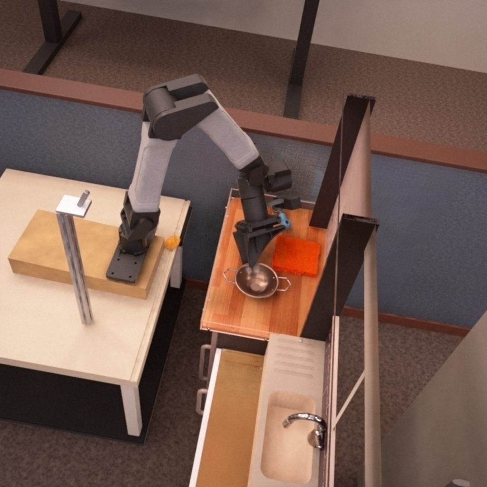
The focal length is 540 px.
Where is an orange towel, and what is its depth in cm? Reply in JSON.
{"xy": [288, 256], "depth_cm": 132.1}
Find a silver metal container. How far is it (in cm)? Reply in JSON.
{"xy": [258, 281], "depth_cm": 127.3}
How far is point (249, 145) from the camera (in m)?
1.12
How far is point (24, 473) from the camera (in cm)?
140.2
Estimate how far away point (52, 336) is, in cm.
116.3
